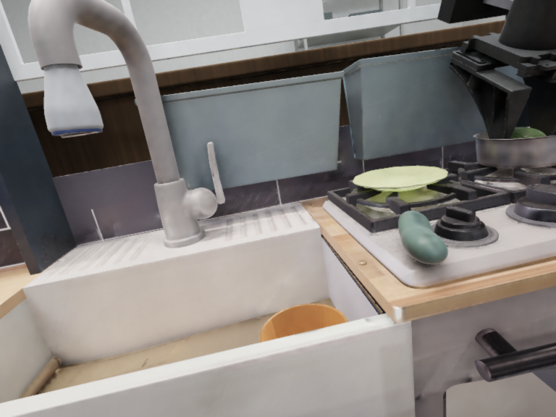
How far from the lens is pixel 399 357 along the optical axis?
0.198 m

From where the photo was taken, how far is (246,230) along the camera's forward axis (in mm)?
368

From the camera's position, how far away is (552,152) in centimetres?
29.8

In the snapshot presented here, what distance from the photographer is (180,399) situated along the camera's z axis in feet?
0.603

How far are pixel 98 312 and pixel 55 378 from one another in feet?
0.262

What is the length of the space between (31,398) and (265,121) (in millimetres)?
322

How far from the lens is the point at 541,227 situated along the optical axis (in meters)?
0.229

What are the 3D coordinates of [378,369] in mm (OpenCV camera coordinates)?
(67, 107, 199)

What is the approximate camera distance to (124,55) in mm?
303

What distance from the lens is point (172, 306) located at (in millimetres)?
340

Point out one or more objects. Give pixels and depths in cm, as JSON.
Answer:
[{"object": "green cucumber", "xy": [412, 232], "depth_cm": 20.4}, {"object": "knob", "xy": [468, 226], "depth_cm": 22.4}, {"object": "yellow-green plate", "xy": [409, 179], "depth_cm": 33.3}, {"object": "tap spout", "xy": [63, 81], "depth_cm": 20.9}, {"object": "tap lever", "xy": [202, 202], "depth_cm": 34.8}]

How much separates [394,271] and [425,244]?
3.7 centimetres

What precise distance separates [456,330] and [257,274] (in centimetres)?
19.7

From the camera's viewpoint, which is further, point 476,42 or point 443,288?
point 476,42

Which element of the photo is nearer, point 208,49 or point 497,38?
point 497,38

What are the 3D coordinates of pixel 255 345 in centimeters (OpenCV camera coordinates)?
(-1.5, 8.8, 19.3)

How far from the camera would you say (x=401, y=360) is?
19.9 centimetres

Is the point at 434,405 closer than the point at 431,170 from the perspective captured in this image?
Yes
